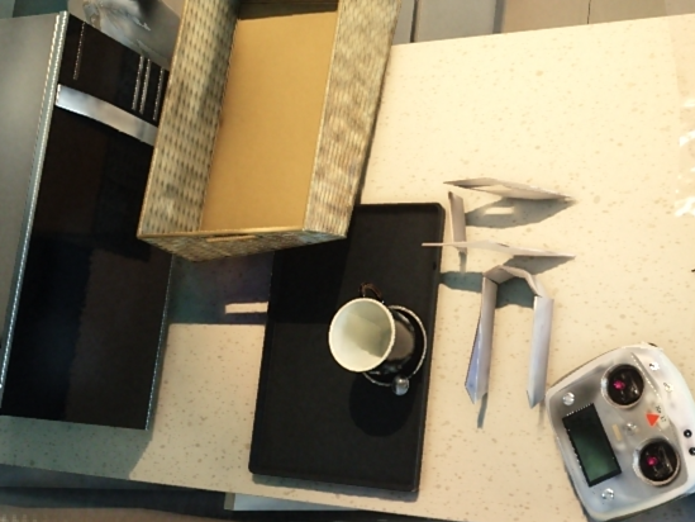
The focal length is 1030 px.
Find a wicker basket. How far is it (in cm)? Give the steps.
Location: (244, 185)
Edges: (163, 104), (367, 146)
Size in the image = sqrt((367 - 163)^2 + (146 - 104)^2) = 208 px
Real size ≈ 28.2 cm
Distance = focal length * real size / size in the image = 1030 * 28.2 / 208 = 139.6 cm
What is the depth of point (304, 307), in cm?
137.5
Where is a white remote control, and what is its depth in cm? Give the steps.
Location: (624, 464)
Edges: (597, 356), (661, 506)
Size in the image = sqrt((661 - 597)^2 + (506 - 356)^2) = 163 px
Real size ≈ 17.4 cm
Distance = focal length * real size / size in the image = 1030 * 17.4 / 163 = 110.0 cm
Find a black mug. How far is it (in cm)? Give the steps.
Location: (360, 323)
Edges: (341, 309), (401, 368)
Size in the image = sqrt((401 - 341)^2 + (368 - 309)^2) = 84 px
Real size ≈ 10.2 cm
Distance = focal length * real size / size in the image = 1030 * 10.2 / 84 = 125.1 cm
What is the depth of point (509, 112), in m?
1.30
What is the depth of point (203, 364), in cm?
143.9
